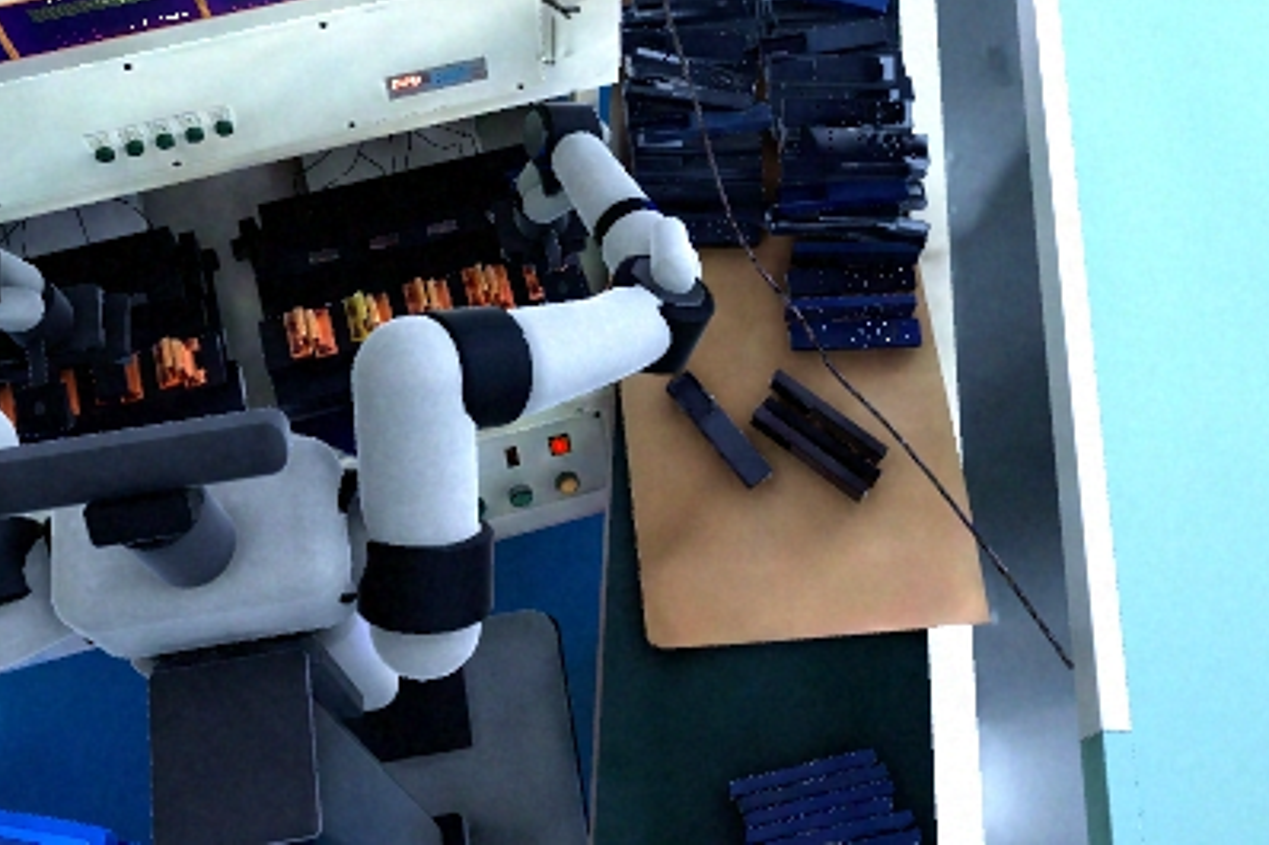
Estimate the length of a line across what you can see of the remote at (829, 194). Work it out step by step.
Real size ≈ 15.1 cm
Opposite edges: (778, 200), (908, 187)
Size in the image = √((908 - 778)² + (200 - 187)²) = 131 px
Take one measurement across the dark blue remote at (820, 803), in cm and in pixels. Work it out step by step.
Real size ≈ 15.4 cm
Opposite edges: (742, 821), (892, 787)
Size in the image = √((892 - 742)² + (821 - 787)²) = 154 px
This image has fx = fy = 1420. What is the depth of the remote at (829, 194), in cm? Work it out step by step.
Depth = focal length · real size / size in the image = 1420 · 15.1 / 131 = 163.7 cm
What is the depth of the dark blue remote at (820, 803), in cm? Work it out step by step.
Depth = focal length · real size / size in the image = 1420 · 15.4 / 154 = 142.0 cm
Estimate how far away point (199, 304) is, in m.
1.650
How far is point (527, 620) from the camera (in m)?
2.054
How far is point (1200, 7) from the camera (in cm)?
131.9
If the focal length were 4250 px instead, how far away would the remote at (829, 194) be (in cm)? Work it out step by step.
Depth = focal length · real size / size in the image = 4250 · 15.1 / 131 = 489.9 cm
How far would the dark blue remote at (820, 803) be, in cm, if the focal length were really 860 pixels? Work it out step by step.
Depth = focal length · real size / size in the image = 860 · 15.4 / 154 = 86.0 cm
